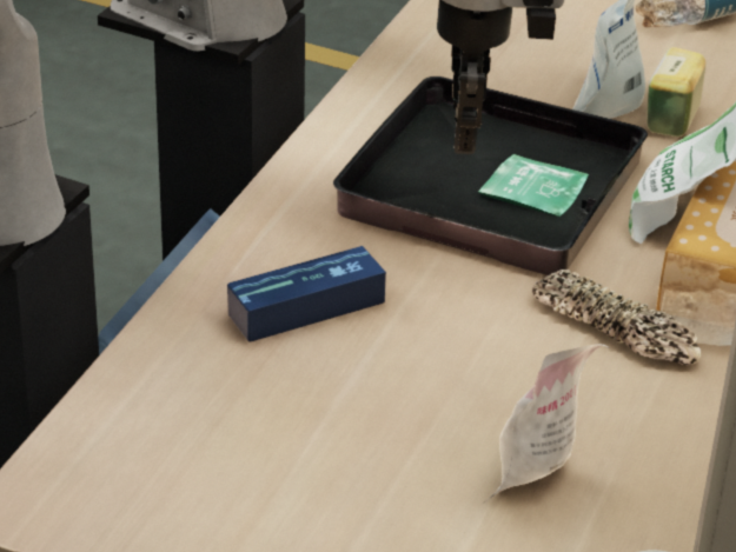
camera range to the green sachet at (526, 191) (metres): 2.2
the dark blue box at (327, 285) range from camera (metres): 2.0
distance the dark blue box at (327, 285) to the green sachet at (526, 191) (metres): 0.3
